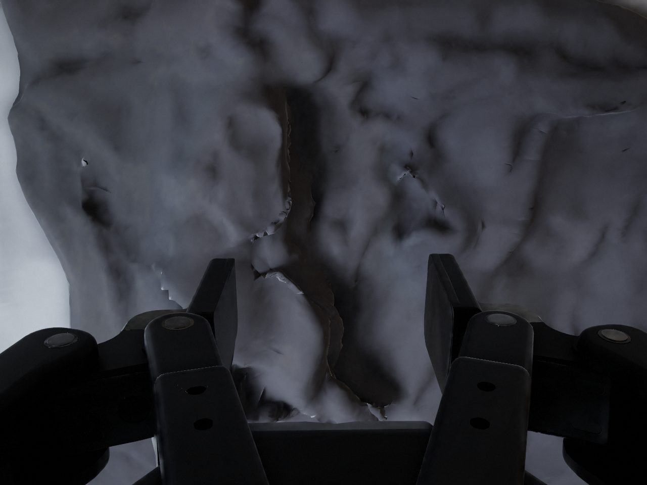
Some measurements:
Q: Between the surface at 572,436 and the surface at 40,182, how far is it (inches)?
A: 8.8
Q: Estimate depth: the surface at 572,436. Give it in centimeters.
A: 11.2
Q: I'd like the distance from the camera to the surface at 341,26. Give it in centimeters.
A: 24.9
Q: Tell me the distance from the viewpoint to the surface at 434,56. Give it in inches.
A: 10.4
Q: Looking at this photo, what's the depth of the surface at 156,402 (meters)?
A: 0.086
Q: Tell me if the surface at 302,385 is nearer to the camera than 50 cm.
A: Yes.
